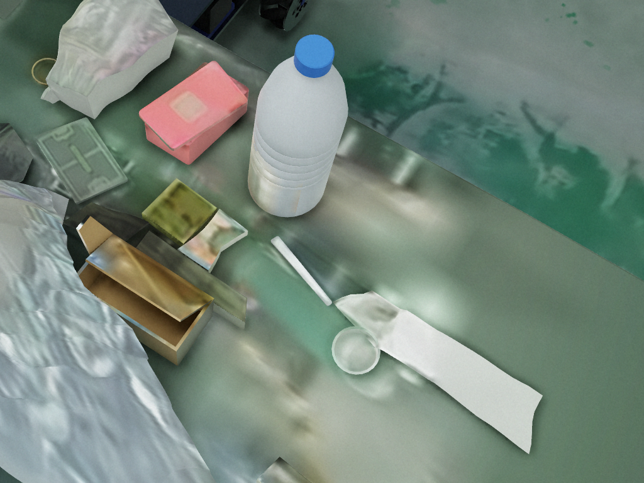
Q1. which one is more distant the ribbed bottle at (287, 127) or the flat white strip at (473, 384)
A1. The flat white strip.

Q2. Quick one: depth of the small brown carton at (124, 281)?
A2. ~80.0cm.

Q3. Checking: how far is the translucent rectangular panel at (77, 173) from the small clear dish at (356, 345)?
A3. ~32.9cm.

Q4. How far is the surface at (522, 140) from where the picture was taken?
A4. ~186.1cm.

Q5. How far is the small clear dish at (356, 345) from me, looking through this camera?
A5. ~88.0cm.

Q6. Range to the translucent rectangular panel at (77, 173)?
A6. ~90.6cm.

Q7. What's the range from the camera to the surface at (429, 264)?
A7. ~92.2cm.

